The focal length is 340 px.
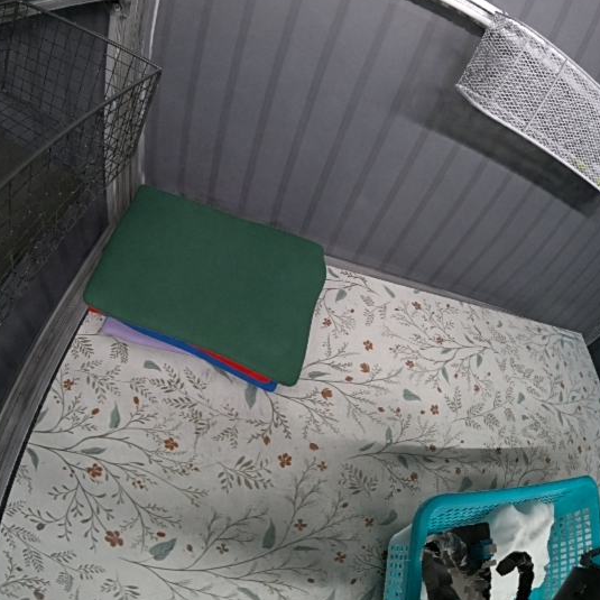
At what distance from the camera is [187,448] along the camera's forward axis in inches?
13.34

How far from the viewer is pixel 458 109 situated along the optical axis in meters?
0.39

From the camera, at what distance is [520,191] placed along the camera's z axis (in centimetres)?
47.4

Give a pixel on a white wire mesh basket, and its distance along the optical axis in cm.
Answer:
[469,99], 29.0 cm

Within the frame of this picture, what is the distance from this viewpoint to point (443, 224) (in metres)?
0.55

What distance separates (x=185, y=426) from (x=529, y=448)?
1.805 feet

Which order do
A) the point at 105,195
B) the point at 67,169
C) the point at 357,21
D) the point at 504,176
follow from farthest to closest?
the point at 105,195, the point at 504,176, the point at 67,169, the point at 357,21

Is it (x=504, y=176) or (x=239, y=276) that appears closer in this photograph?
(x=239, y=276)

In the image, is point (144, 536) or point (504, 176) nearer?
point (144, 536)

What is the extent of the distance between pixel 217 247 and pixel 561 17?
596 mm

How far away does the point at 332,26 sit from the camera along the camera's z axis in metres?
0.32

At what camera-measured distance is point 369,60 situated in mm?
352

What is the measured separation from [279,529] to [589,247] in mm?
751

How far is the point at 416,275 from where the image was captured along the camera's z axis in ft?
2.08

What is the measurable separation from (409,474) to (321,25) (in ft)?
1.91

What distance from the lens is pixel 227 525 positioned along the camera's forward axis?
0.30m

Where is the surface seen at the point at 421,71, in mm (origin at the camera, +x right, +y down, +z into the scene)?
(167, -292, 355)

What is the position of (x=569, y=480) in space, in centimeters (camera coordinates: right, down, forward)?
(35.9, 25.4, 31.3)
